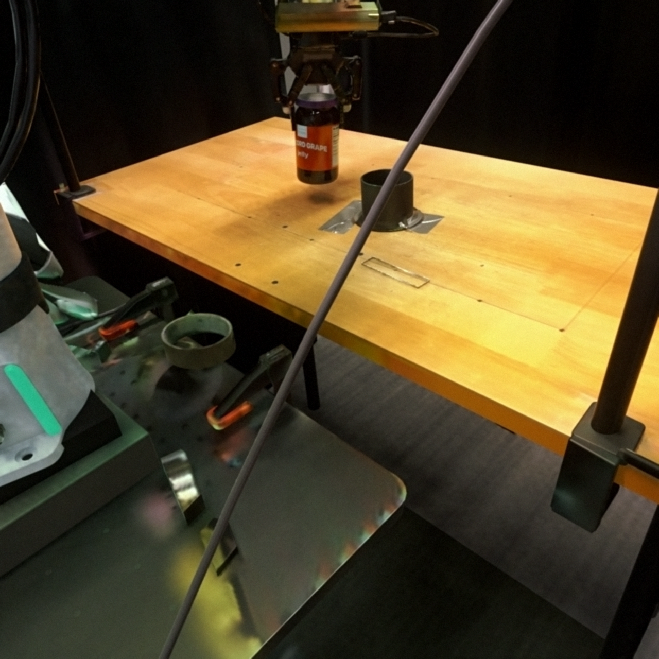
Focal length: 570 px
nearer the camera? the tape roll at pixel x=199, y=359 or the jar at pixel x=325, y=122
(a) the tape roll
(b) the jar
a
please estimate depth for pixel x=48, y=279
(a) 1516 mm
(b) 691 mm
(c) 3326 mm
b
How far into the scene is pixel x=207, y=106, counting from the camera?
(a) 2749 mm
(b) 676 mm
(c) 1363 mm
(d) 335 mm
c
Find the depth of pixel x=624, y=376.
(a) 972 mm
(b) 2122 mm
(c) 445 mm
c
Find the distance between pixel x=88, y=446 and the camera.
(a) 484 mm
(b) 970 mm
a
